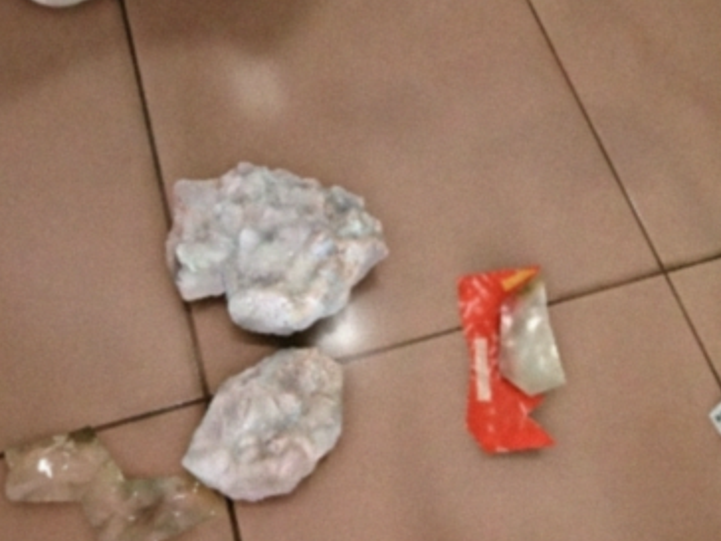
the red wrapper at column 498, row 395 distance from viewpoint ... 0.23 m.
range to the paper ball at column 250, row 462 ... 0.19 m.
camera depth of point column 145, row 199 ... 0.27 m.
range to the clear plastic scrap at column 102, row 494 ... 0.20 m.
depth at the crumpled paper at column 282, row 222 ... 0.22 m.
point column 692, row 48 distance from viewpoint ... 0.39 m.
depth reading for point column 54, row 62 ... 0.30 m.
